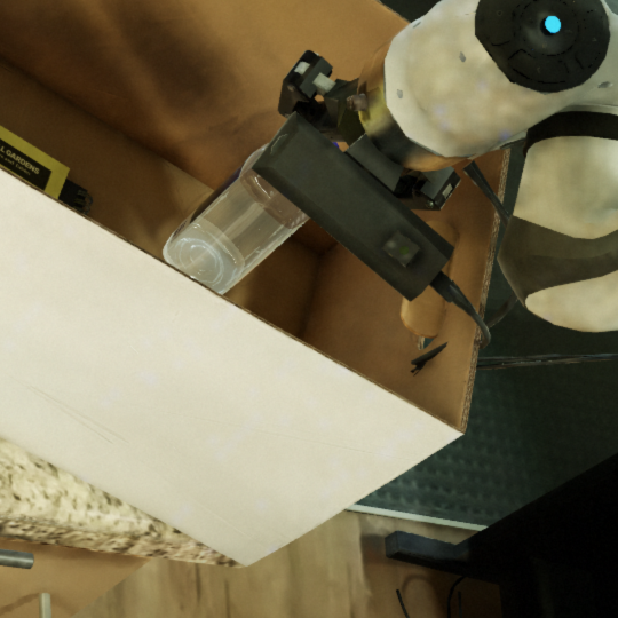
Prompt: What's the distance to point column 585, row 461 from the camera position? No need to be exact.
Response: about 283 cm

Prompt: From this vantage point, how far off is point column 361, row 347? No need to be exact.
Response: about 130 cm

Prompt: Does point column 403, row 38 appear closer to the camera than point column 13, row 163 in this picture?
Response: yes

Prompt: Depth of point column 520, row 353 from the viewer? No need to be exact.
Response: about 287 cm

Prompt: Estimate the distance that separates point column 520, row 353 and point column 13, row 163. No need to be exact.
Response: about 171 cm

